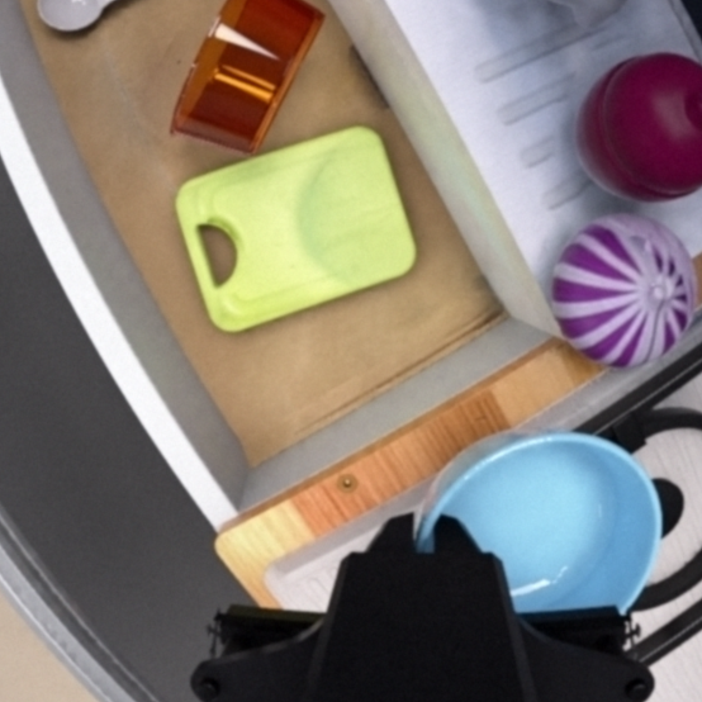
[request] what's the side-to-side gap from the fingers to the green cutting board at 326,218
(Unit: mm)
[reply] Roughly 48 millimeters to the left.
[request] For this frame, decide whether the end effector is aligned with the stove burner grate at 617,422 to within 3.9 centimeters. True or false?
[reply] false
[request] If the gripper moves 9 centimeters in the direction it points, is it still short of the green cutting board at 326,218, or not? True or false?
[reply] true
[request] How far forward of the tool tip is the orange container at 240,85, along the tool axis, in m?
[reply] About 0.052 meters along the axis.
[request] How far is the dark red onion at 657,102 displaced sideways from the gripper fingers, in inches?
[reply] Roughly 2.8 inches to the right for the dark red onion at 657,102.
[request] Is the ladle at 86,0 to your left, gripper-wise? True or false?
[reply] true
